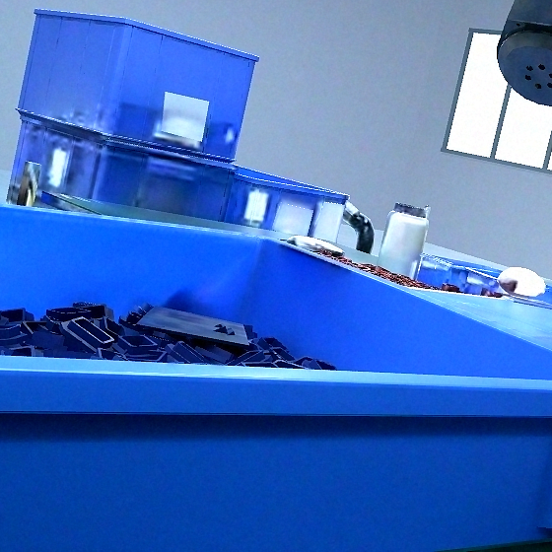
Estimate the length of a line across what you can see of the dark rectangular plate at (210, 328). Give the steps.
True size: about 6.7 cm
Edges: (144, 316), (246, 335)
Size in the image = sqrt((246 - 144)^2 + (335 - 316)^2) = 104 px
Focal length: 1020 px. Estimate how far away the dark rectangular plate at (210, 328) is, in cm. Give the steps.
Distance from the camera = focal length * true size / size in the image = 1020 * 6.7 / 104 = 65.7 cm
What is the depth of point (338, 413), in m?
0.358
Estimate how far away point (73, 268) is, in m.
0.672
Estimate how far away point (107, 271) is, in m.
0.687
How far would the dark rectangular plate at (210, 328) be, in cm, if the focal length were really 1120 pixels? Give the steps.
Distance from the camera = focal length * true size / size in the image = 1120 * 6.7 / 104 = 72.2 cm
